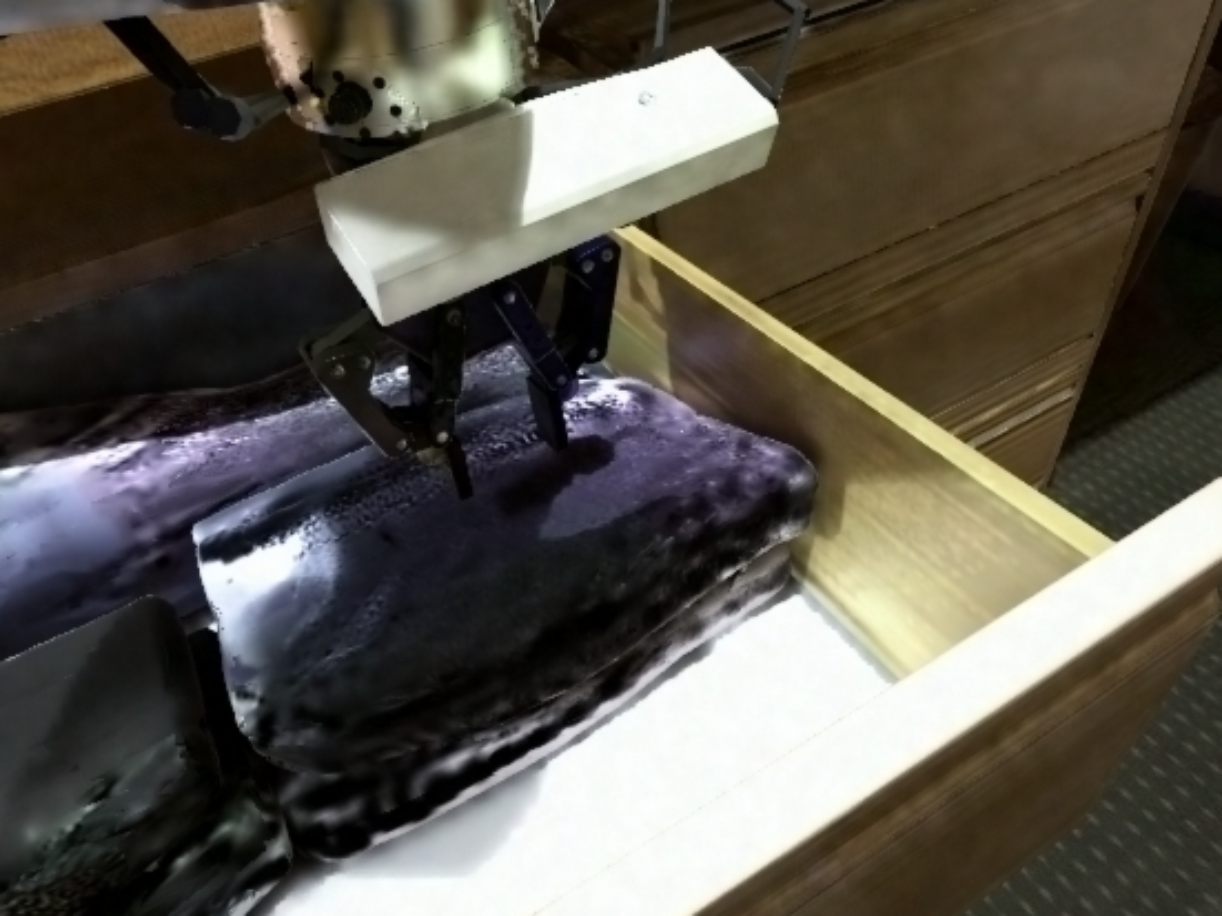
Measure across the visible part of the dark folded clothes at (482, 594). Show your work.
Actual size ≈ 28.7 cm
Endpoints: (233, 708), (798, 451)
Apparent size = √((798 - 233)² + (708 - 451)²) = 621 px
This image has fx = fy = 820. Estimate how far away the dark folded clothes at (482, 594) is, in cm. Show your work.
Distance from the camera = focal length · actual size / apparent size = 820 · 28.7 / 621 = 37.9 cm
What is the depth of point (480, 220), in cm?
21.7
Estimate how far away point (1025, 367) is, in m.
0.979
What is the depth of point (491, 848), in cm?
37.7
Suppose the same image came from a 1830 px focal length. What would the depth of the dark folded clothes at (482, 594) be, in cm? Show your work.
Distance from the camera = focal length · actual size / apparent size = 1830 · 28.7 / 621 = 84.6 cm
